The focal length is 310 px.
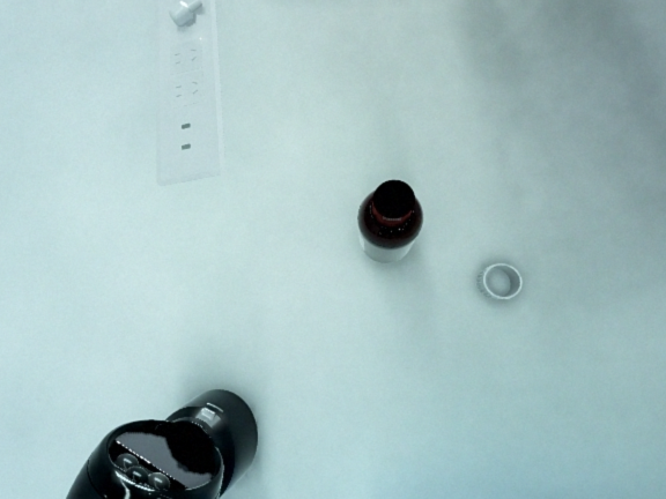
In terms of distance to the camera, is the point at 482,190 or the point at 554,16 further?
the point at 554,16

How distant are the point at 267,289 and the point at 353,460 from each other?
0.560 feet

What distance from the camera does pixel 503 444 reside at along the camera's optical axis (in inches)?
10.42

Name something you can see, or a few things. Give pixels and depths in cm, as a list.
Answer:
- white power strip (194, 109): 36.2 cm
- dark brown medicine bottle (392, 203): 23.2 cm

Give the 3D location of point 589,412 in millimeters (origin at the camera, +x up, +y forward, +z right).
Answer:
(-131, 263, 203)

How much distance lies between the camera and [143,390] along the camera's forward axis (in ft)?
0.999

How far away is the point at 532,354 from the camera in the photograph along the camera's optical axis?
275 millimetres

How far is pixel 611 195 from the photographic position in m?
0.294

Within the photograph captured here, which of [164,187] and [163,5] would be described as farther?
[163,5]

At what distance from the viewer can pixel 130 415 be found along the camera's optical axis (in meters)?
0.301

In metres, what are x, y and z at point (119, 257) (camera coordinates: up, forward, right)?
(-0.009, 0.337, -0.243)

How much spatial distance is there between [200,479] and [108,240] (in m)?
0.277

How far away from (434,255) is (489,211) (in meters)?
0.066

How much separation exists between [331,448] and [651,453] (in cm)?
24.6

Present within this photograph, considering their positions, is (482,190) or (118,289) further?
(118,289)

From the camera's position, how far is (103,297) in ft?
1.081

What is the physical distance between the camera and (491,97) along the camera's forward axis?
32.4cm

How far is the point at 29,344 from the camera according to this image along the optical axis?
0.328 m
